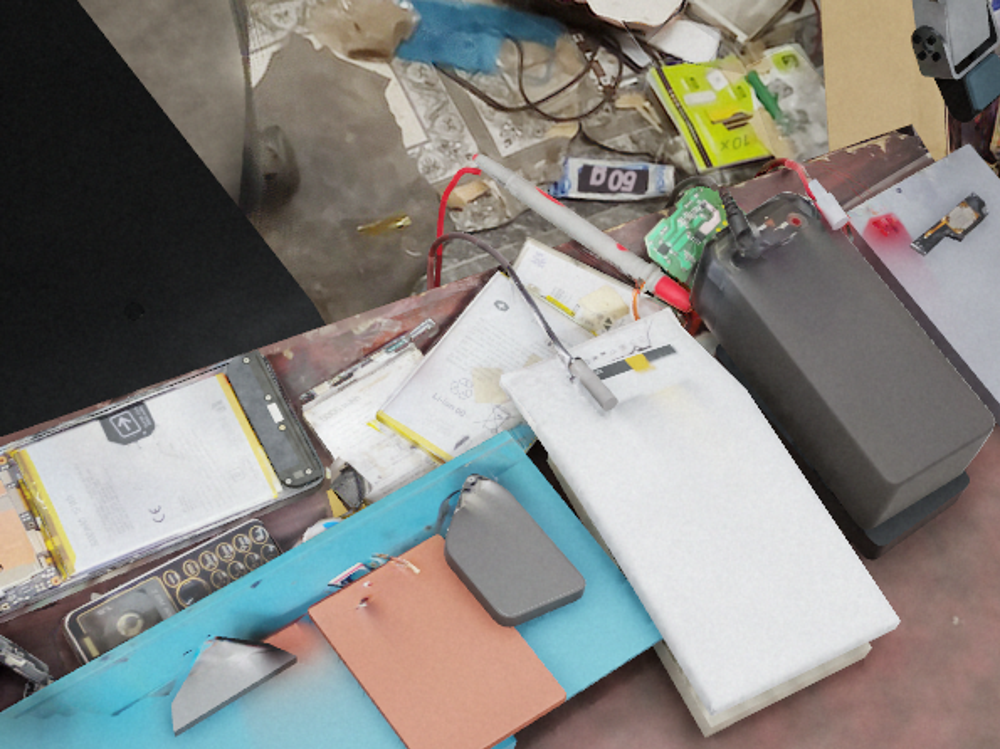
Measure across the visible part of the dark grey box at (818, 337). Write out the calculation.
Physical size ≈ 16.9 cm
Edge pixels: (724, 209), (944, 510)
Size in pixels = √((944 − 724)² + (510 − 209)²) = 373 px
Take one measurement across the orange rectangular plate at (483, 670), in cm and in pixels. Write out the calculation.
Physical size ≈ 6.1 cm
Edge pixels: (371, 700), (487, 613)
Size in pixels = √((487 − 371)² + (700 − 613)²) = 145 px
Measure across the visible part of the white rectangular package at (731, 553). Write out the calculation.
Physical size ≈ 17.8 cm
Edge pixels: (594, 337), (806, 670)
Size in pixels = √((806 − 594)² + (670 − 337)²) = 395 px
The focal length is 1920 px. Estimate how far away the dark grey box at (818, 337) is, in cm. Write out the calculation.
Distance = focal length × physical size ÷ size in pixels = 1920 × 16.9 ÷ 373 = 87.0 cm
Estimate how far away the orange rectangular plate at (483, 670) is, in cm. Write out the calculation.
Distance = focal length × physical size ÷ size in pixels = 1920 × 6.1 ÷ 145 = 80.8 cm
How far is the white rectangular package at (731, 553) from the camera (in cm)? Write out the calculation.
Distance = focal length × physical size ÷ size in pixels = 1920 × 17.8 ÷ 395 = 86.5 cm
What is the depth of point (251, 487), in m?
0.835
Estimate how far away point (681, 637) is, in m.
0.794
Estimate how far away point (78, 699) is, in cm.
76.6
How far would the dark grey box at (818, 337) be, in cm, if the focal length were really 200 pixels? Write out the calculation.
Distance = focal length × physical size ÷ size in pixels = 200 × 16.9 ÷ 373 = 9.1 cm
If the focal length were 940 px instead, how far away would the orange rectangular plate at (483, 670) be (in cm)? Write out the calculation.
Distance = focal length × physical size ÷ size in pixels = 940 × 6.1 ÷ 145 = 39.5 cm
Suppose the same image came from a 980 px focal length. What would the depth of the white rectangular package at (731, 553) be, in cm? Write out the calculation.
Distance = focal length × physical size ÷ size in pixels = 980 × 17.8 ÷ 395 = 44.2 cm
